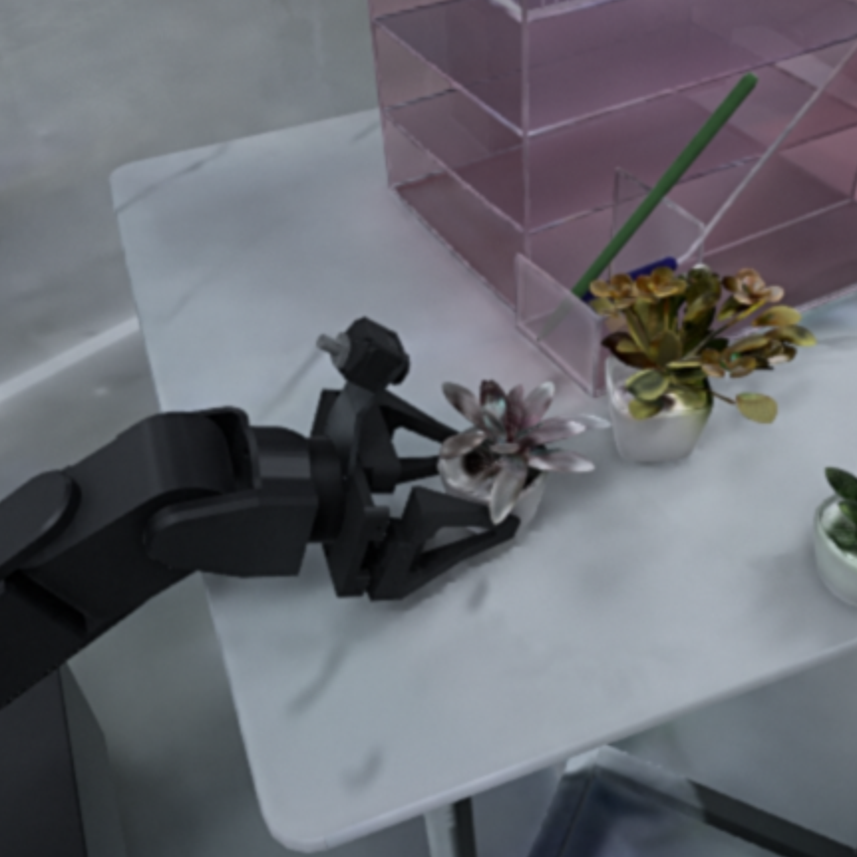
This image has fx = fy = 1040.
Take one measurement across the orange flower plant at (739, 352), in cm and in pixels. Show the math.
Physical span: about 13.2 cm
Endpoints: (604, 373), (816, 341)
Apparent span = sqrt((816 - 604)^2 + (373 - 341)^2) = 214 px
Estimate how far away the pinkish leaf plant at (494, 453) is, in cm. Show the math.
Physical span: about 7.8 cm
Endpoints: (439, 451), (586, 458)
Apparent span = sqrt((586 - 439)^2 + (458 - 451)^2) = 147 px
Distance = focal length * physical span / apparent span = 1040 * 7.8 / 147 = 55.2 cm
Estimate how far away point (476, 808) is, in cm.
127.2
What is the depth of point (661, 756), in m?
1.306
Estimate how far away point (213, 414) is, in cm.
54.8
